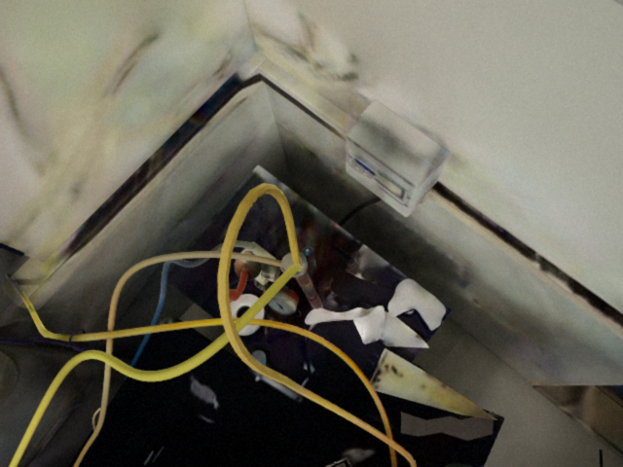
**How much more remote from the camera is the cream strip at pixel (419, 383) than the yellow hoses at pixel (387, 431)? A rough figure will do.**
0.22 meters

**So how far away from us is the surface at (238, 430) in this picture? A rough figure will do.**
1.02 meters

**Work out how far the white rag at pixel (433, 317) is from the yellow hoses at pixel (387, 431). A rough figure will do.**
0.35 meters

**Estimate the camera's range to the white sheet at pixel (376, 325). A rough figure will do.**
1.08 meters

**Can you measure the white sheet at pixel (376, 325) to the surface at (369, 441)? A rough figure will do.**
0.24 meters

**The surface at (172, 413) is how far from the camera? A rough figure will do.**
1.02 meters

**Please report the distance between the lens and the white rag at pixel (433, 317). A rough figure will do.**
1.10 meters

